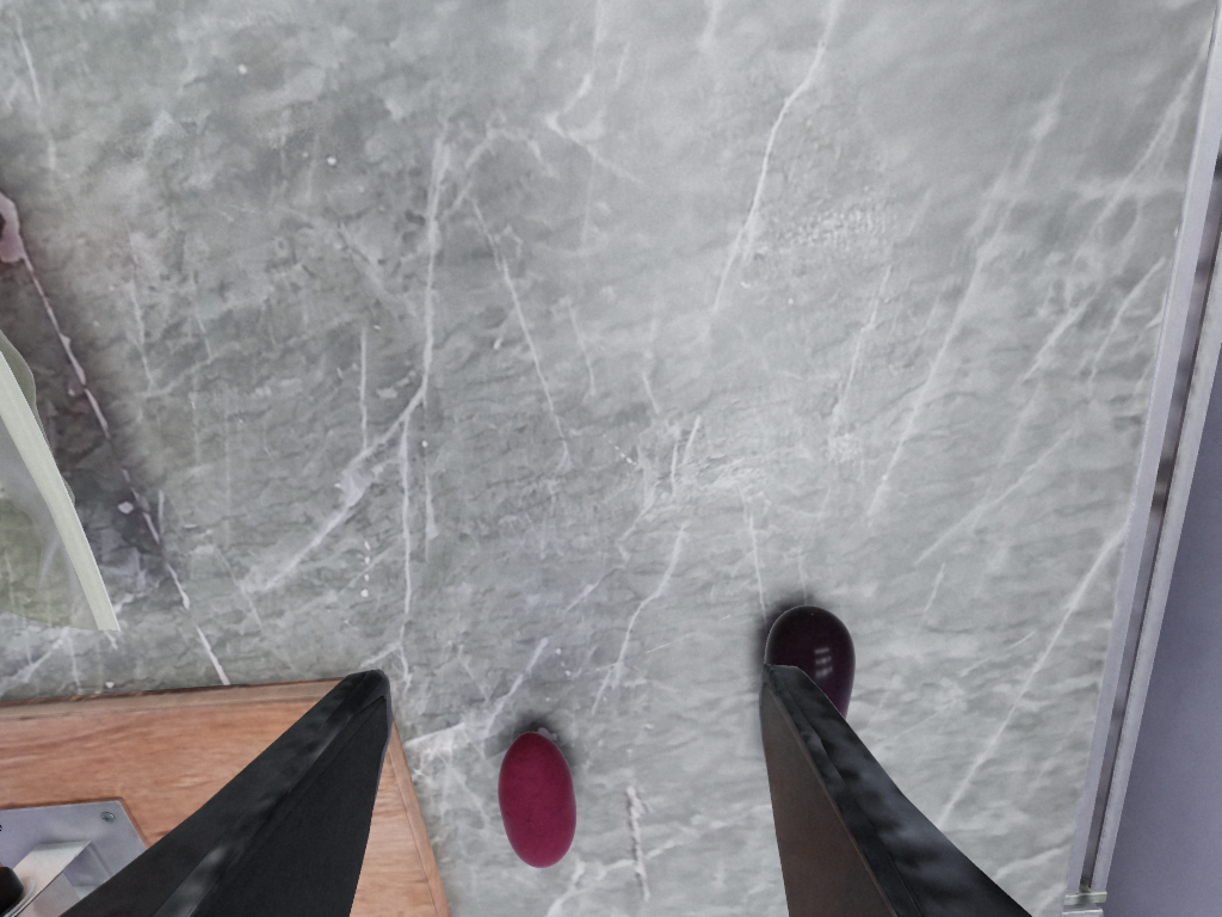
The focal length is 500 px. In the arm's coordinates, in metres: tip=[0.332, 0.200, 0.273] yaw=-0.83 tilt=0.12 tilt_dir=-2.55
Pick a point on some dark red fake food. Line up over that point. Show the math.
Dark red fake food: pixel (542, 811)
Where the gripper would land: (606, 447)
Offset right in the image ≈ -0.033 m
Offset up in the image ≈ -0.190 m
Image right, in the arm's axes = (cos(yaw), sin(yaw)) = (cos(-0.83), sin(-0.83)) = (0.675, -0.738)
Image up, in the arm's axes = (-sin(yaw), cos(yaw)) = (0.738, 0.675)
Move = offset right × image right + offset up × image up = -0.033 × (0.675, -0.738) + (-0.190) × (0.738, 0.675) = (-0.162, -0.104) m
Target = tip + move = (0.332, 0.200) + (-0.162, -0.104) = (0.170, 0.096) m
Length of the move = √((-0.162)² + (-0.104)²) = 0.193 m
Lined up before the move (within 0.02 m)? 0.193 ≥ 0.02, so no
